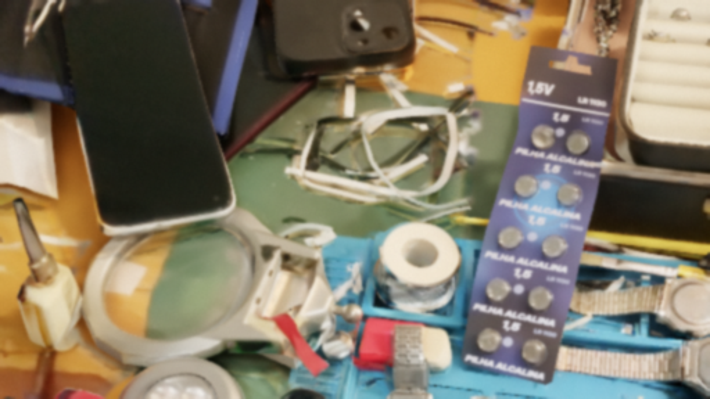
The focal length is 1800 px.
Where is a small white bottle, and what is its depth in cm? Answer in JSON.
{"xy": [54, 315], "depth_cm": 93.1}
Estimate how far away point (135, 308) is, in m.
0.948
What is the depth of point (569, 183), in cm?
92.7
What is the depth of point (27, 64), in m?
1.020
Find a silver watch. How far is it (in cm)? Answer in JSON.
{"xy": [409, 338], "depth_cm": 91.5}
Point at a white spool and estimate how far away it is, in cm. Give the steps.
Location: (416, 280)
Opposite edges: (406, 310), (427, 223)
Apparent size = √((427 − 406)² + (310 − 223)²) = 89 px
Real size ≈ 4.7 cm
Distance = focal length × real size / apparent size = 1800 × 4.7 / 89 = 95.1 cm
